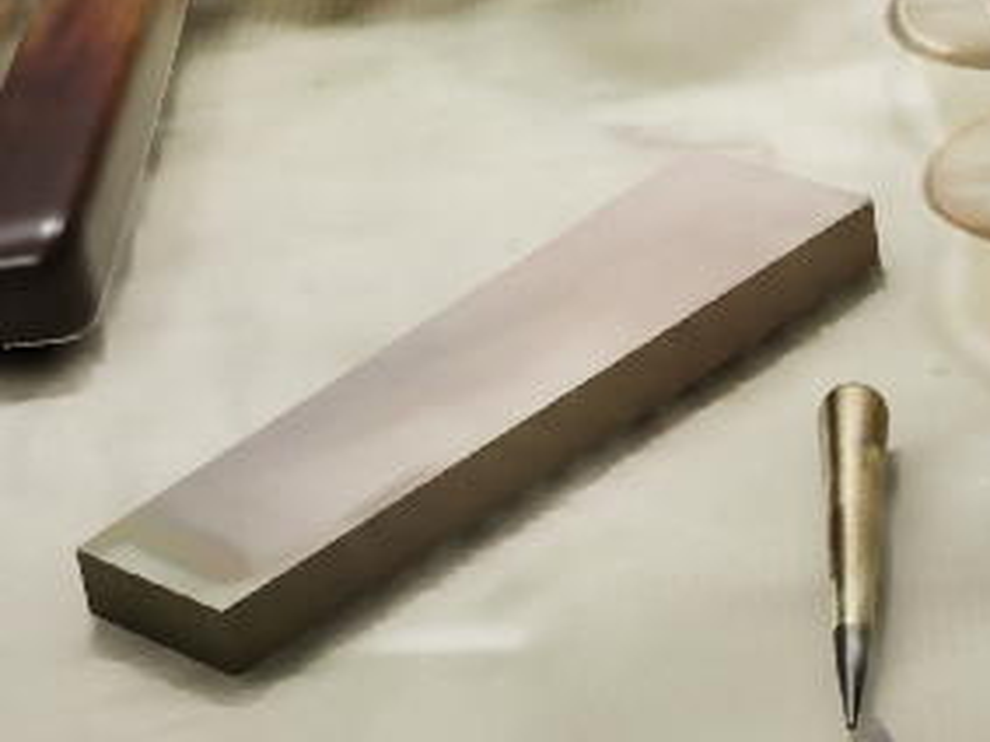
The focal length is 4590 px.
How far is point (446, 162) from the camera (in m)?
1.274
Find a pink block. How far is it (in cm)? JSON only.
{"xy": [564, 393], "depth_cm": 112.2}
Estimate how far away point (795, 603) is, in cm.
106.9
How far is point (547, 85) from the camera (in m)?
1.308
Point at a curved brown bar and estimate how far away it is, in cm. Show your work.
Position in the image: (103, 99)
Opposite edges: (11, 59), (160, 99)
Apparent size = sqrt((160 - 11)^2 + (99 - 59)^2) = 154 px
Actual size ≈ 4.5 cm
Depth = focal length * actual size / apparent size = 4590 * 4.5 / 154 = 134.1 cm
